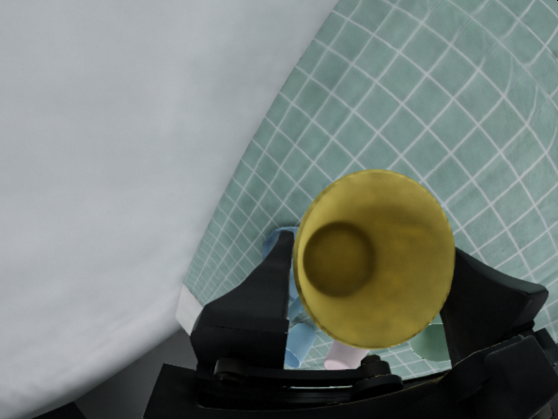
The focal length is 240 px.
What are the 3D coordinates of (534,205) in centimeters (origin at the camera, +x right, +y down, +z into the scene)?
(29.0, -0.5, 16.2)

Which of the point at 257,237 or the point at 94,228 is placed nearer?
the point at 94,228

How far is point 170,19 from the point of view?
0.426ft

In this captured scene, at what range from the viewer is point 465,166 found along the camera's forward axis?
0.686 feet

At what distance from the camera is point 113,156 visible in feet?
0.658

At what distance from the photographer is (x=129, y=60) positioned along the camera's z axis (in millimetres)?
136

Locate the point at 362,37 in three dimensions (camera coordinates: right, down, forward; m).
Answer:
(0.099, -0.204, 0.223)

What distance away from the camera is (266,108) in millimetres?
341

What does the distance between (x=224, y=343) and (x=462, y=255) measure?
0.339 feet

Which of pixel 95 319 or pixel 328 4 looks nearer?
pixel 328 4

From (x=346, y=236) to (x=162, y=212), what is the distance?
312 mm

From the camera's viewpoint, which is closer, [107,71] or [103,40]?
[103,40]

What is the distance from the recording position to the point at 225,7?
0.495ft

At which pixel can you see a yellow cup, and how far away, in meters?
[364,263], 0.166 meters

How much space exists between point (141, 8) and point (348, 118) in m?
0.251

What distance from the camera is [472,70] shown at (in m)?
0.165

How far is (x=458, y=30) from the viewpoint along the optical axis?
0.500ft

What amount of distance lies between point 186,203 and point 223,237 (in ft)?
0.548
